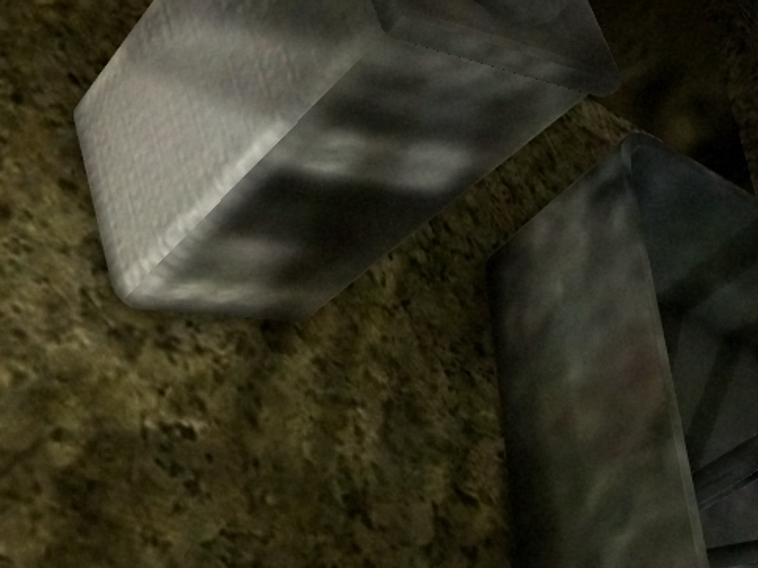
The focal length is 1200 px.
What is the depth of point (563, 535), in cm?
38.6
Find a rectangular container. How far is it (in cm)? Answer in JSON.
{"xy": [224, 190], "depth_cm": 31.3}
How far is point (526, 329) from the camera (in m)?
0.43
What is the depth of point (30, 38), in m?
0.38
